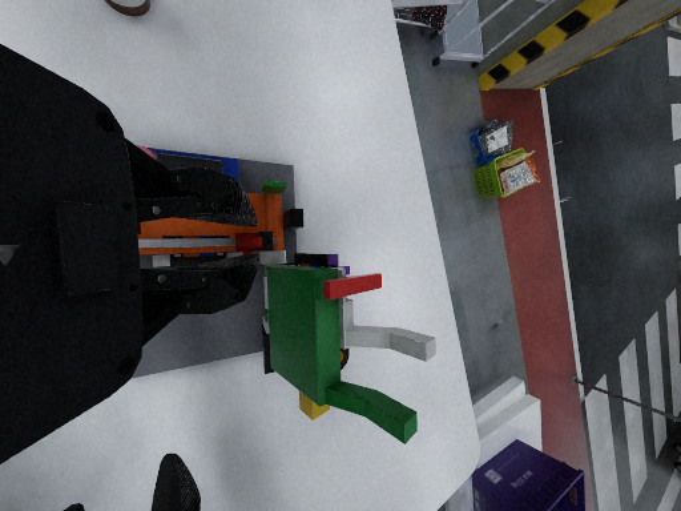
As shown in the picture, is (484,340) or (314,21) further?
(484,340)

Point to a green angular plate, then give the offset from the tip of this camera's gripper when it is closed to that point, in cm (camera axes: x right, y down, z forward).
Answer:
[303,362], offset (4.8, 9.4, -2.6)

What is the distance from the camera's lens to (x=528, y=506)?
120.9 cm

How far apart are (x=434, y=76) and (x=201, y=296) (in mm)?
1870

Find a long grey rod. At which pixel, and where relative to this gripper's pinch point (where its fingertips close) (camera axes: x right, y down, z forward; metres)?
[200, 241], offset (-0.045, 0.001, -0.001)

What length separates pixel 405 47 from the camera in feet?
4.386

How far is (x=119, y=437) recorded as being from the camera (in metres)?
0.227

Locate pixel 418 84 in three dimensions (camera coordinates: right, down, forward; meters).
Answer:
(0.471, -1.036, 1.384)

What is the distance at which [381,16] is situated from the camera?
34.8 centimetres

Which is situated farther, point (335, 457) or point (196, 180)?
point (335, 457)

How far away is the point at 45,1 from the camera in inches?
7.93

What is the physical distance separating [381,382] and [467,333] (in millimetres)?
1542

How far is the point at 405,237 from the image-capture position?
0.374 m

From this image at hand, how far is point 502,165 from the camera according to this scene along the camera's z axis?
4.777ft

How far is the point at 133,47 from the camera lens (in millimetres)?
227

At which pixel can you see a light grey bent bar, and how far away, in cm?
[366, 337], 16.9 cm

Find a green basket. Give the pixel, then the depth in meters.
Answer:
(520, 169), 1.436 meters

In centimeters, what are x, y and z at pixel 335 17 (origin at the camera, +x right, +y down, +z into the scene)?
(-0.6, -32.9, 31.7)

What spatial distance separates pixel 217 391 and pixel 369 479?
0.919ft

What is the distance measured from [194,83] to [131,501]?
441mm

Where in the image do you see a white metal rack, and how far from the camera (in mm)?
[454, 33], 1394 mm

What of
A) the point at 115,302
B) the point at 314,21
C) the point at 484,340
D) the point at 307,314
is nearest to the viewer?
the point at 115,302
